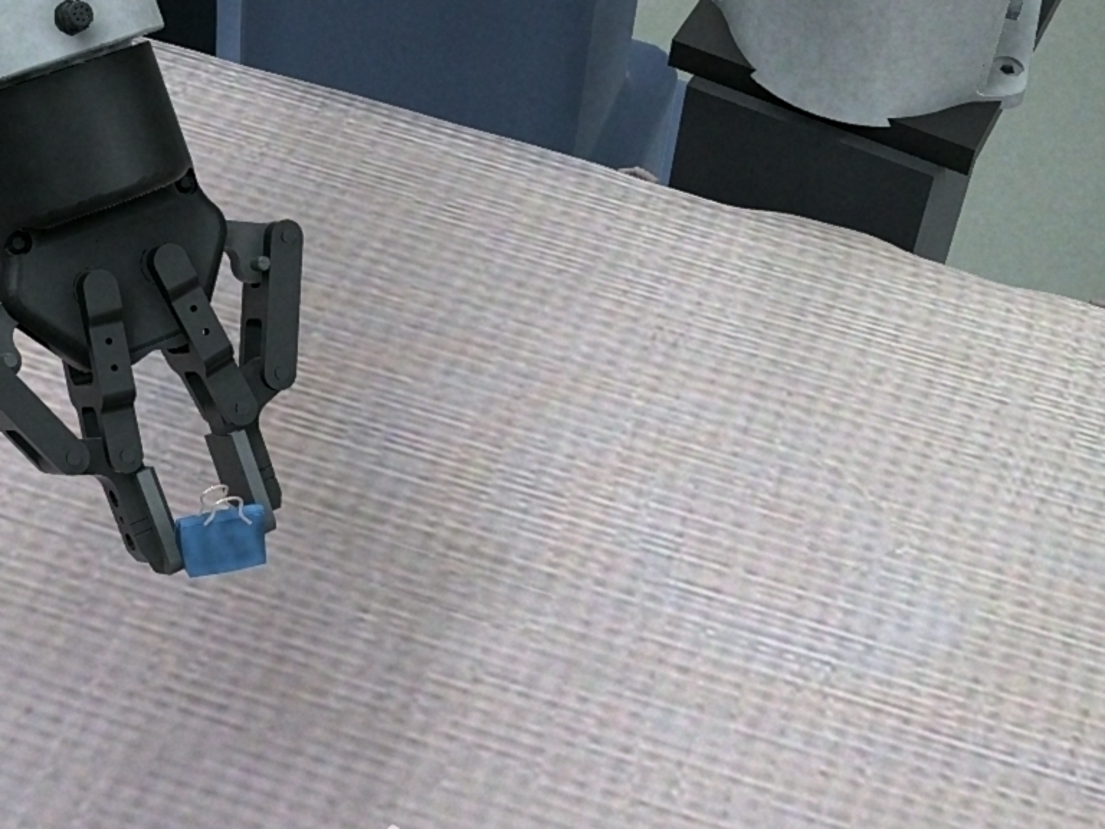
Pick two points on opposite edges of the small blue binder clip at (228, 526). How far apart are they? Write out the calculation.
True size ≈ 3.3 cm
Edge pixels: (174, 536), (264, 521)
Size in the image = √((264 − 174)² + (536 − 521)²) = 91 px
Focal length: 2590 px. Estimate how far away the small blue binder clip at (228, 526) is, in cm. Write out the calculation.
Distance = focal length × true size ÷ size in the image = 2590 × 3.3 ÷ 91 = 93.9 cm
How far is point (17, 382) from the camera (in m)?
0.852
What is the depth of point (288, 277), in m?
0.899
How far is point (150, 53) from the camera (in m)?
0.863
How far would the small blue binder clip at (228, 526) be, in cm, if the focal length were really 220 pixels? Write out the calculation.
Distance = focal length × true size ÷ size in the image = 220 × 3.3 ÷ 91 = 8.0 cm
